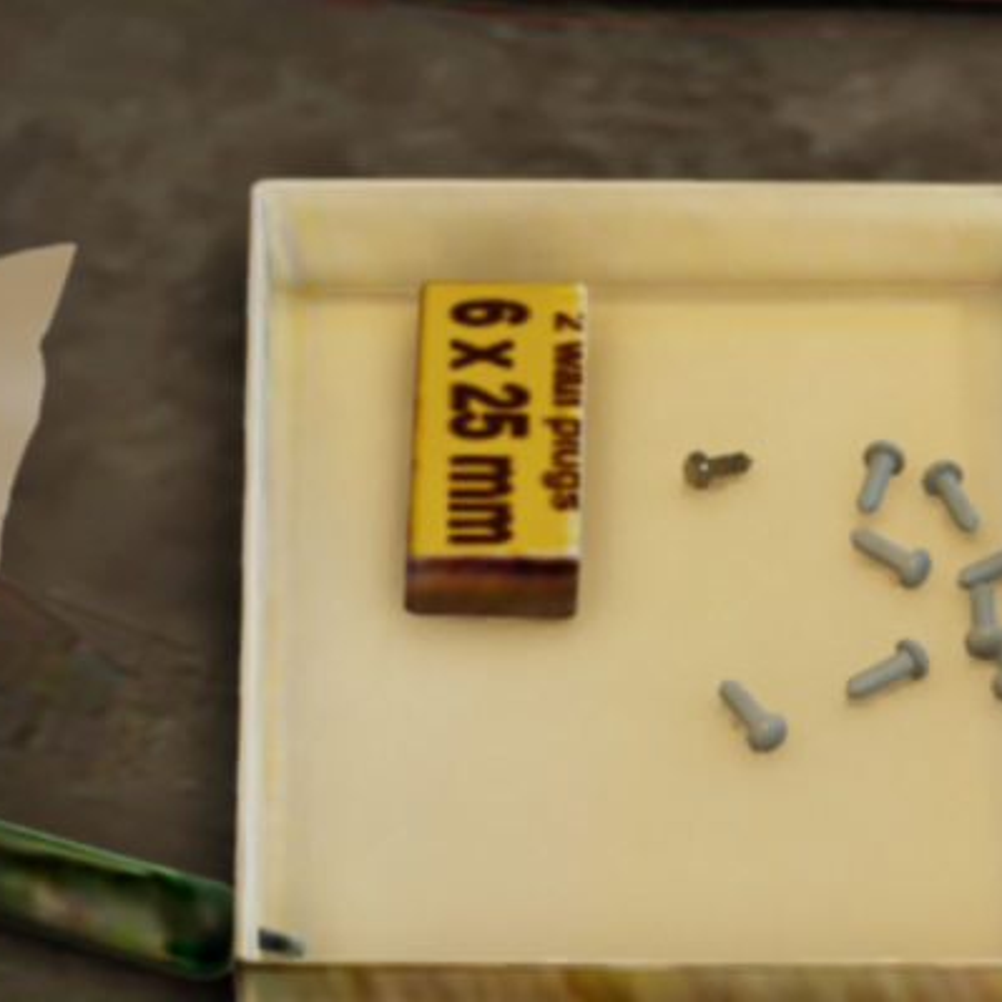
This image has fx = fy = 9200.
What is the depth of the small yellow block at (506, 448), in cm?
92.0
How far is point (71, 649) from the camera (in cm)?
91.2
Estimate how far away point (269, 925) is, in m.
0.882
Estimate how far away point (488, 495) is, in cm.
91.4
